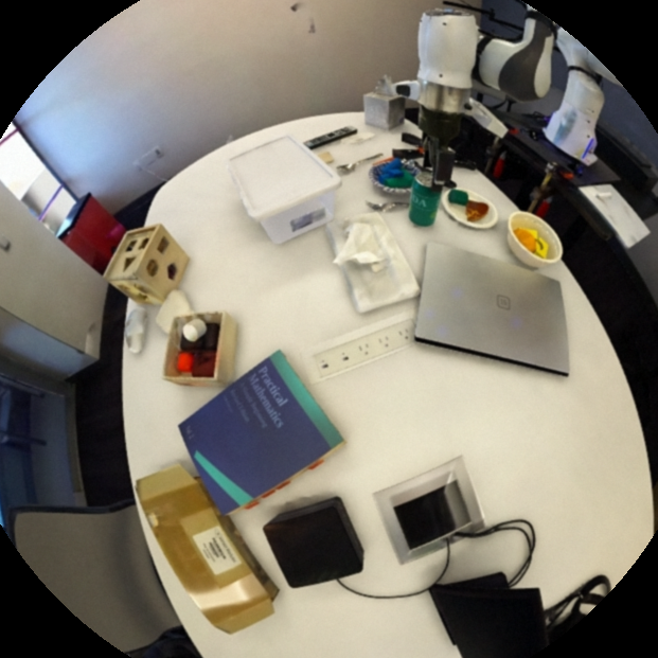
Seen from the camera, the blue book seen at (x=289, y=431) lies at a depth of 14.7 inches.
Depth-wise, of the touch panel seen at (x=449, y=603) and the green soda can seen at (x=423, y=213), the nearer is the touch panel.
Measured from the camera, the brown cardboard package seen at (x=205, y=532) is 11.9 inches away.
